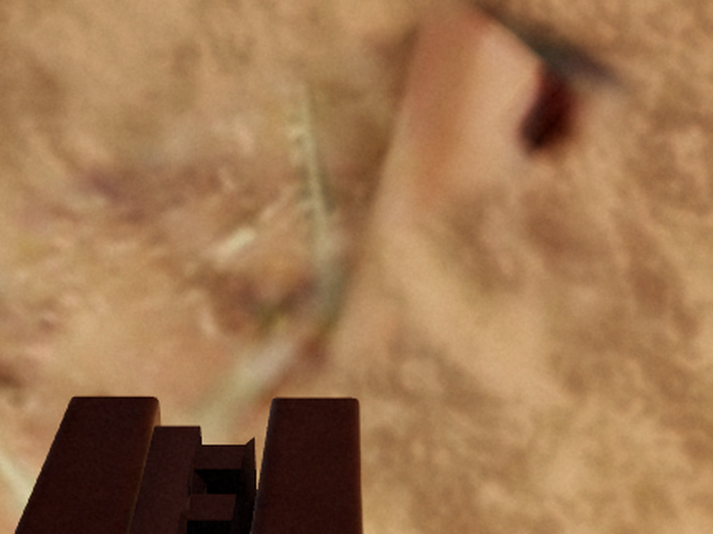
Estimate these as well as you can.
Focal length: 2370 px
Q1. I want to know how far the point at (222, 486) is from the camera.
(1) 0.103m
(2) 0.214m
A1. 1

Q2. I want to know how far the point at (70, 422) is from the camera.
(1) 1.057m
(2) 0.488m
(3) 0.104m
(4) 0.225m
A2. 3

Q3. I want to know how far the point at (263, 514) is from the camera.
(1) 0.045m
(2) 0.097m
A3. 2

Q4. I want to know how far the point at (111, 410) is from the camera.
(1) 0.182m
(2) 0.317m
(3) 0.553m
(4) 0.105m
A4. 4

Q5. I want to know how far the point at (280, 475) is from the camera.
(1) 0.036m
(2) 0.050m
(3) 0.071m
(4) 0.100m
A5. 4

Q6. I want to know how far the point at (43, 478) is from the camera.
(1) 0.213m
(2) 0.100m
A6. 2

